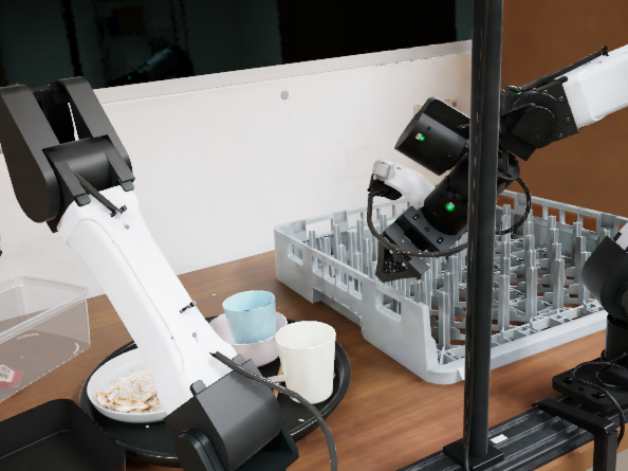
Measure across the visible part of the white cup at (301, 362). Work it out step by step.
Physical span ≈ 6.5 cm
Endpoints: (281, 362), (333, 362)
Apparent span = 333 - 281 = 52 px
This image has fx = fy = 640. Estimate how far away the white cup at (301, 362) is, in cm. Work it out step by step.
Distance = focal length × physical span / apparent span = 640 × 6.5 / 52 = 80.0 cm
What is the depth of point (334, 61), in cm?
142.3
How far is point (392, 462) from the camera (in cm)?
69.1
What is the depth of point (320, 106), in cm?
138.2
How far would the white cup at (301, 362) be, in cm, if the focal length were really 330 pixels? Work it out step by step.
Distance = focal length × physical span / apparent span = 330 × 6.5 / 52 = 41.2 cm
